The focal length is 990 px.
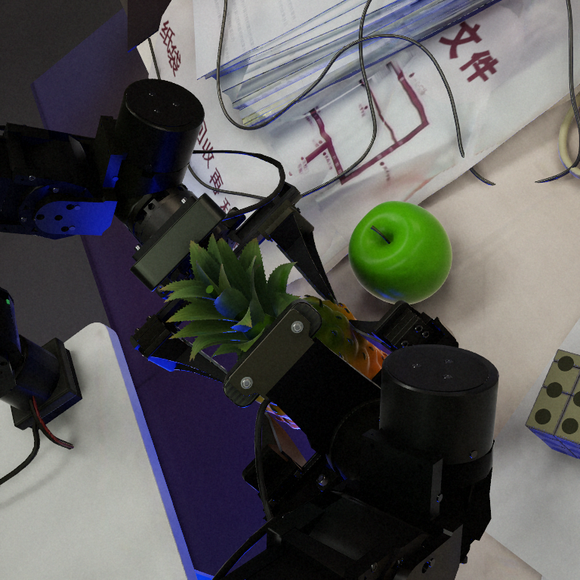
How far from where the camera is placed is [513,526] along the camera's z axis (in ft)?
2.242

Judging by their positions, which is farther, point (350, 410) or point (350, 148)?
point (350, 148)

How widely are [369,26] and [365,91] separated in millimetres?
56

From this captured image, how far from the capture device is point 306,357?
59.4 cm

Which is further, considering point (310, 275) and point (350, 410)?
point (310, 275)

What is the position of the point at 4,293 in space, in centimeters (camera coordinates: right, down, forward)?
(-25.6, 0.3, 88.6)

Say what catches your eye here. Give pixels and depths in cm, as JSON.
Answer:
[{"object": "black cable", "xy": [368, 94], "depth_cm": 85.5}, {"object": "green apple", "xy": [392, 237], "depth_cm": 76.4}]

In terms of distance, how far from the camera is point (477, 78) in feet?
2.713

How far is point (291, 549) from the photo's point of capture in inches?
18.86

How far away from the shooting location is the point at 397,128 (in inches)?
33.54

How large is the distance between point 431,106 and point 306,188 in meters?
0.133

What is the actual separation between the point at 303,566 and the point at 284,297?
0.231m

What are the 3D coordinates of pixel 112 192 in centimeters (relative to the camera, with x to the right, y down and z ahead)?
(-13.5, -7.5, 75.4)

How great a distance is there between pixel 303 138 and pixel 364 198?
94 mm

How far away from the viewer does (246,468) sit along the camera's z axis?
0.645 metres

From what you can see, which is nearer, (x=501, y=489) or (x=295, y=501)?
(x=295, y=501)

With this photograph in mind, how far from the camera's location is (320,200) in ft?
2.870

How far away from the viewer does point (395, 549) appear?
474 mm
